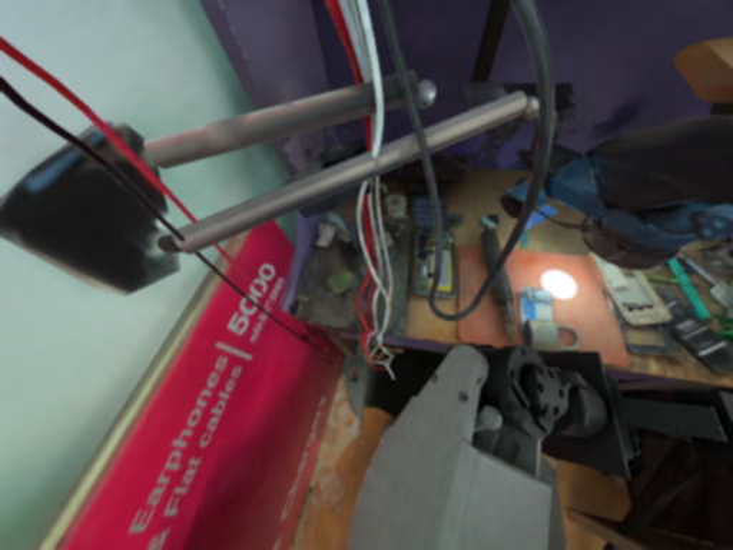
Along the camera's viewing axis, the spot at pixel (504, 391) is 0.152 m out.
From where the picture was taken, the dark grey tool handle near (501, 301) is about 0.389 m away.
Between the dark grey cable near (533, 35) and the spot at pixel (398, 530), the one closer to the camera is the dark grey cable near (533, 35).
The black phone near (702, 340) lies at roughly 0.352 m from the camera.
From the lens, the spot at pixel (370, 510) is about 0.165 m away.
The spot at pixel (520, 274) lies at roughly 0.433 m from the camera.
